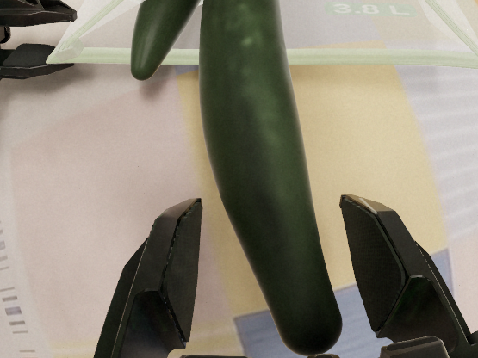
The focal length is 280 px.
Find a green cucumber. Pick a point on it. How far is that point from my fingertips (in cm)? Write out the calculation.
Where the fingertips would meet: at (273, 203), depth ≈ 10.9 cm
Green cucumber: at (255, 52), depth ≈ 9.4 cm
Forward = object depth − fingertip depth = 9.4 − 10.9 = -1.5 cm
Right of the fingertips ≈ -0.7 cm
Down from the fingertips ≈ -5.6 cm
Total distance = √(forward² + right² + down²) = √((-1.5)² + (-0.7)² + (-5.6)²) = 5.8 cm
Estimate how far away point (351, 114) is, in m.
0.15
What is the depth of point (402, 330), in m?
0.07
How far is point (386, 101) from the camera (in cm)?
15.6
